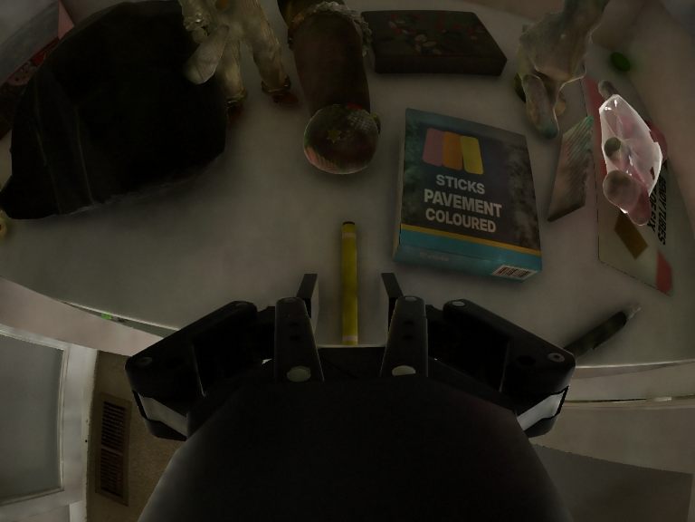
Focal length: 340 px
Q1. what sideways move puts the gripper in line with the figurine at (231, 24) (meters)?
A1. Just about 0.069 meters to the left.

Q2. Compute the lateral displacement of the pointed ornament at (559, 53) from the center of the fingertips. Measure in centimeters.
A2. My estimate is 15.8 centimeters to the right.

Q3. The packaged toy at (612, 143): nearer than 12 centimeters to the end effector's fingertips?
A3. No

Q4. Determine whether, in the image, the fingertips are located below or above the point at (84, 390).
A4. In the image, the fingertips are above the point at (84, 390).

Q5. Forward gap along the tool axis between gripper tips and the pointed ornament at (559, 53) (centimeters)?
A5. Around 5.5 centimeters forward.

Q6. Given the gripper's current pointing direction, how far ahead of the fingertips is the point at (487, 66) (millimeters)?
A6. The point at (487, 66) is 113 millimeters ahead.

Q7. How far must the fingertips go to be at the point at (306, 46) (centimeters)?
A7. 16.7 centimeters.

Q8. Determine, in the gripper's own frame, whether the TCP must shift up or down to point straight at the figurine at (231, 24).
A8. Move the gripper up.

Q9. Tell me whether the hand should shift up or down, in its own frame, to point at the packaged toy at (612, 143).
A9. The gripper should go up.

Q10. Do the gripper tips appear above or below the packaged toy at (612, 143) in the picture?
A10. In the picture, the gripper tips are below the packaged toy at (612, 143).

